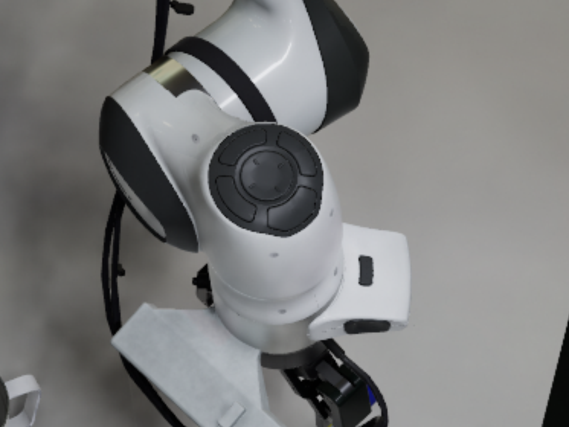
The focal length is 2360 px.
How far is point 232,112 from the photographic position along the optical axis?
57.55 inches

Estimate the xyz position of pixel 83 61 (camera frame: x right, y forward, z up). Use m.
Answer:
(-0.173, 2.030, 0.131)

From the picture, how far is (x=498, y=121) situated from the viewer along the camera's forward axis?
205.7cm

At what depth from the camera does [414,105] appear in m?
2.054

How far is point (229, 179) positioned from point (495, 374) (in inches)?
22.62

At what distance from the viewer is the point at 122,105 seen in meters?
1.469

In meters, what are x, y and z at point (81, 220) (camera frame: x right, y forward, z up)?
(-0.167, 1.941, -0.006)

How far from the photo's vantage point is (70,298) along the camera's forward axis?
74.77 inches

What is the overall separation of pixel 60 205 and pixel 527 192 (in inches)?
15.72

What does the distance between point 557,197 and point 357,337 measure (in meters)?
0.233

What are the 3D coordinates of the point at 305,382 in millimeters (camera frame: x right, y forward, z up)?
(15, 1649, -118)

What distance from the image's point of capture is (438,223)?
1.989 meters

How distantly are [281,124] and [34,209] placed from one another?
0.563m

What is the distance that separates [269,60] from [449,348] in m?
0.519

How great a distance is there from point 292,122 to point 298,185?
0.090 m

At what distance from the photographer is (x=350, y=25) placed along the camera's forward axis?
1.490m

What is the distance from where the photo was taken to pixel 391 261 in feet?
5.057

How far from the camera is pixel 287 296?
146.2cm
